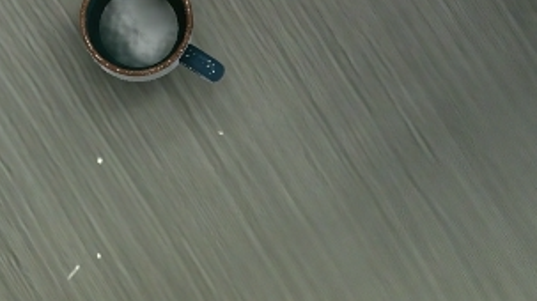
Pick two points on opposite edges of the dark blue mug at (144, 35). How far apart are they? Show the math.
Actual span ≈ 6.1 cm
Opposite edges: (95, 61), (191, 11)
Span in the image = √((191 - 95)² + (61 - 11)²) = 108 px
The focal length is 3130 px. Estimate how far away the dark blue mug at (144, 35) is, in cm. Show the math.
Depth = focal length × actual span / span in the image = 3130 × 6.1 / 108 = 176.8 cm
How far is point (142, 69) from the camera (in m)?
1.778
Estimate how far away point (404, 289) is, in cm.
183.7
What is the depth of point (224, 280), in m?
1.845
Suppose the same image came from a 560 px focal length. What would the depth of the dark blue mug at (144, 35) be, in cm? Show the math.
Depth = focal length × actual span / span in the image = 560 × 6.1 / 108 = 31.6 cm
